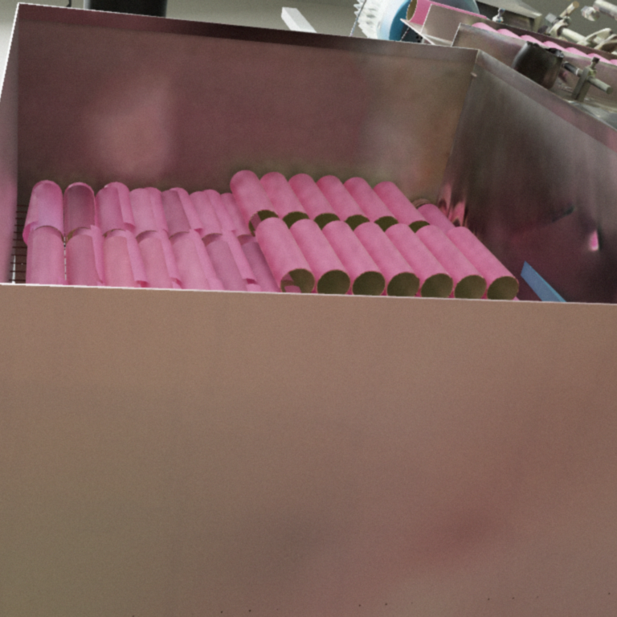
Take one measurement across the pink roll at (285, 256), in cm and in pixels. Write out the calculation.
Actual span ≈ 5.3 cm
Opposite edges: (268, 265), (300, 250)
Span in the image = √((300 - 268)² + (265 - 250)²) = 35 px
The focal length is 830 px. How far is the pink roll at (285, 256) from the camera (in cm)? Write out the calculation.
Depth = focal length × actual span / span in the image = 830 × 5.3 / 35 = 125.7 cm
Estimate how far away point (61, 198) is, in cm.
141.7
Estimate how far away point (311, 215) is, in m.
1.378
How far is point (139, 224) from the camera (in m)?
1.350
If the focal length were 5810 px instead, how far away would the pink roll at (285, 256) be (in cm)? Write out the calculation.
Depth = focal length × actual span / span in the image = 5810 × 5.3 / 35 = 879.8 cm
